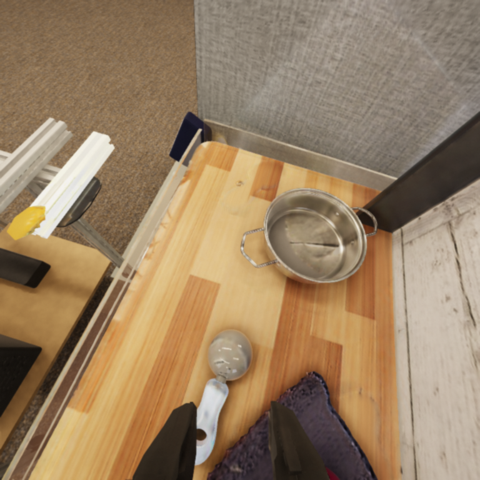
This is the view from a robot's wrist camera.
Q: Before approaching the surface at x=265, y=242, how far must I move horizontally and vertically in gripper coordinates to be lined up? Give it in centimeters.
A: right 2.8, up 10.1
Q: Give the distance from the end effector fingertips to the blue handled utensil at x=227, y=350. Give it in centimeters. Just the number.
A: 5.1
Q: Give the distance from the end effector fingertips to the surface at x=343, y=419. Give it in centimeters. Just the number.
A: 10.7
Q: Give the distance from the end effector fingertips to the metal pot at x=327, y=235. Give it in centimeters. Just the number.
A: 19.0
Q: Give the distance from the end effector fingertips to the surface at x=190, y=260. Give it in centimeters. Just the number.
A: 13.2
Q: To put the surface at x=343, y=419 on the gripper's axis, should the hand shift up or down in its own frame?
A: down
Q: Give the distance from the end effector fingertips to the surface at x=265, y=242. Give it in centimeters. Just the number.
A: 14.0
